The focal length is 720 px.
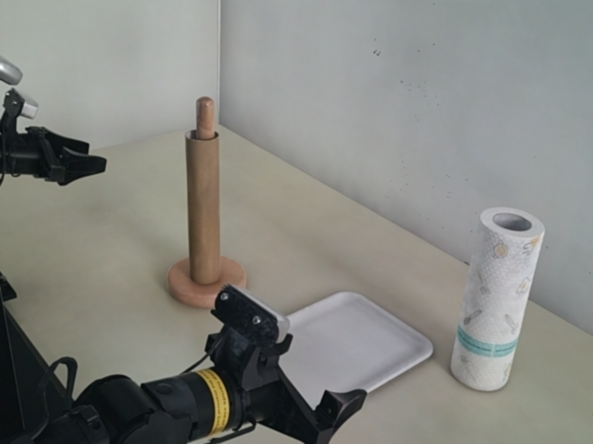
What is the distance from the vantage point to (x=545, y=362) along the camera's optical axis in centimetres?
105.3

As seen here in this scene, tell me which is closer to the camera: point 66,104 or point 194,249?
point 194,249

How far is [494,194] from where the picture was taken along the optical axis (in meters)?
1.20

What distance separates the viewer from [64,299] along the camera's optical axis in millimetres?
1128

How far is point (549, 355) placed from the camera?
1.07 m

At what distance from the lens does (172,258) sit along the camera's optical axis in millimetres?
1250

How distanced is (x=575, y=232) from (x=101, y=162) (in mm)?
723

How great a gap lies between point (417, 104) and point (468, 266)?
304 millimetres

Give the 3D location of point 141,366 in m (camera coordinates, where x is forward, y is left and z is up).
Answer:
(0.998, 0.215, -0.201)

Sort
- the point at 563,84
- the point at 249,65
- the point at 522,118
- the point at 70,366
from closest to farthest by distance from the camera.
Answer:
the point at 70,366, the point at 563,84, the point at 522,118, the point at 249,65

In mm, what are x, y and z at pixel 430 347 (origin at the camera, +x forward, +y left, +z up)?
(1047, -196, -183)

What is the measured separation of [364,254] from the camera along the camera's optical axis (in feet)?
4.26

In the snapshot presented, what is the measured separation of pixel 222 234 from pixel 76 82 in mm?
521

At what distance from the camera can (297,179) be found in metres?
1.57

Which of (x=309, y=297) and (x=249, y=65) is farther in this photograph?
(x=249, y=65)

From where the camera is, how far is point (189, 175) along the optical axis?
3.491 ft

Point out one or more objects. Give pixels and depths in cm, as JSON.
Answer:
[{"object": "white paper towel roll", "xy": [480, 348], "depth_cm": 95.9}, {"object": "empty brown cardboard tube", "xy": [204, 173], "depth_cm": 105.3}]

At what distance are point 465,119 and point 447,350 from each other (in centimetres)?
39.5
